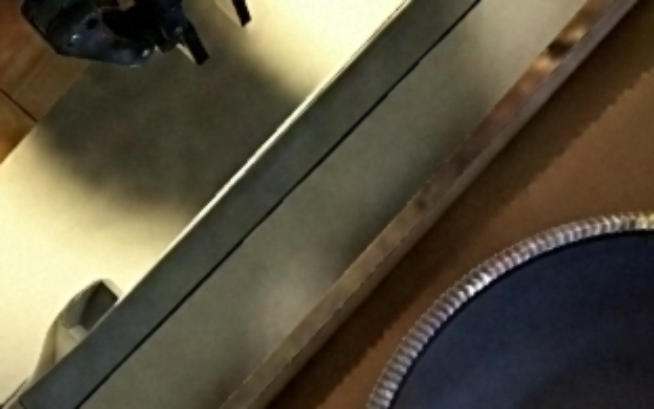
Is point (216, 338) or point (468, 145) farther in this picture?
point (216, 338)

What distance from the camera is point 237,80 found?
71.9 cm

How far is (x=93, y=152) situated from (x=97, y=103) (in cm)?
4.0

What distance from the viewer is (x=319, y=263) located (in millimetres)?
417

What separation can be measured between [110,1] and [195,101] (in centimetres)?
90.0

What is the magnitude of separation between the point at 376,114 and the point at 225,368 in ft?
0.46

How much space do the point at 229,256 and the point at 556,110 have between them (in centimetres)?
16.8

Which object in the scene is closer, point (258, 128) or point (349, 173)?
point (349, 173)

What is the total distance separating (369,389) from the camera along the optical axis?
41.2 centimetres

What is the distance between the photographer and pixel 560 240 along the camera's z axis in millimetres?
361

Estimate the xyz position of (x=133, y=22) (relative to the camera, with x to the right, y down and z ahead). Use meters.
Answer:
(-0.086, -0.081, 0.381)

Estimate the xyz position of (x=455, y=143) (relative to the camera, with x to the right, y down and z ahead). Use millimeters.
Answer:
(60, -29, 428)

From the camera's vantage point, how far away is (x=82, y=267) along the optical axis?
696 mm

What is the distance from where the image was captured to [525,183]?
42.5 cm

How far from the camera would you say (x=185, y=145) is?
71.1cm

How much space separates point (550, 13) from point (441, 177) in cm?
11.2

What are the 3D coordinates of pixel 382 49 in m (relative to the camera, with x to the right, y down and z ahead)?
(0.026, -0.074, 0.425)

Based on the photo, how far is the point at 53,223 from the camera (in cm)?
69.4

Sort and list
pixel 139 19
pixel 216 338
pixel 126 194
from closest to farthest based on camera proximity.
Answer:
pixel 139 19 → pixel 216 338 → pixel 126 194

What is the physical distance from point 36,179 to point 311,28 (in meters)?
0.26

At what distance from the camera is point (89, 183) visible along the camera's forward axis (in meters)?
0.70

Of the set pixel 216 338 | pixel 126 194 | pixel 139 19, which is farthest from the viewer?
pixel 126 194

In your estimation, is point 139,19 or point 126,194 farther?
point 126,194
